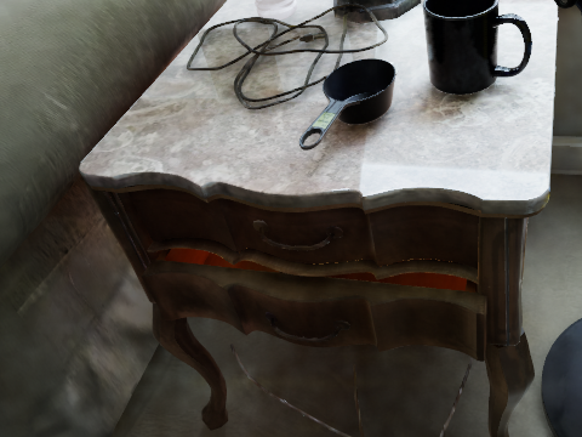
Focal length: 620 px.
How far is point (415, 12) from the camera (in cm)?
89.7
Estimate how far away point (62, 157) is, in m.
0.716
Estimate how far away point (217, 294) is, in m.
0.774
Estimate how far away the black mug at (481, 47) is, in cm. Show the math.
Physical span ≈ 11.5 cm
Edge pixels: (427, 47), (531, 47)
Span in pixels = 531 - 427 = 104 px
Depth = focal length · physical span / span in pixels = 620 · 11.5 / 104 = 68.6 cm
